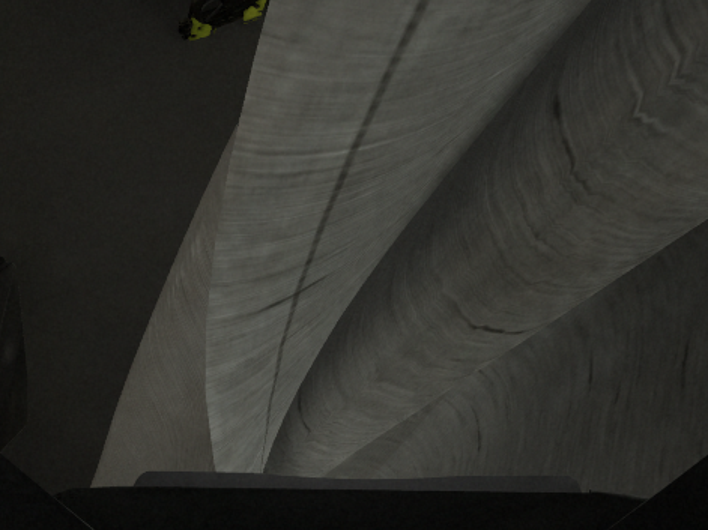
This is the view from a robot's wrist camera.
Input: Estimate the distance between the camera and the point at (104, 281).
Output: 152 centimetres
Input: which one closer to camera, the point at (137, 263) or the point at (469, 137)?
Output: the point at (469, 137)
Input: What's the distance between the point at (14, 128) and the point at (469, 137)?
Output: 147 centimetres
Input: In this image, which is closer: the point at (602, 389) or the point at (281, 27)?
Output: the point at (281, 27)
Input: The point at (281, 27) from the point at (104, 281), distance?
Output: 143 centimetres
